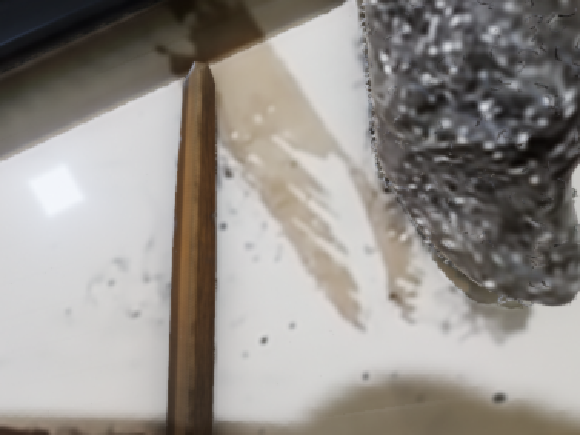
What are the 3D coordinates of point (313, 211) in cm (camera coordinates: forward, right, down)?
(13.9, 0.4, -0.2)

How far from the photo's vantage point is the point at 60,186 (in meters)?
0.119

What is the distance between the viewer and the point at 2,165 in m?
0.115

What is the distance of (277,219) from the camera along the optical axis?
0.136 meters

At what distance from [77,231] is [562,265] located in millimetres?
128

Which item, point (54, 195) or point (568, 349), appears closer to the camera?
point (54, 195)

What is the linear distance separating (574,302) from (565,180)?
0.192 feet

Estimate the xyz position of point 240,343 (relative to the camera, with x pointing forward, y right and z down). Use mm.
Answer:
(130, -18, 39)

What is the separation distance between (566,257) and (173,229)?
100 mm

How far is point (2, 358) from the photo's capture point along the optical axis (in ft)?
0.362

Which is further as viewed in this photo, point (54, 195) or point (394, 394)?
point (394, 394)

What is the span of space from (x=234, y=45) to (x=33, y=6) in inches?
2.62

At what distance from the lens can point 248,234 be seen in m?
0.133

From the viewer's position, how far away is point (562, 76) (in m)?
0.110

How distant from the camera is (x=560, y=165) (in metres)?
0.114

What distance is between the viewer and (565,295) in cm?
11.8
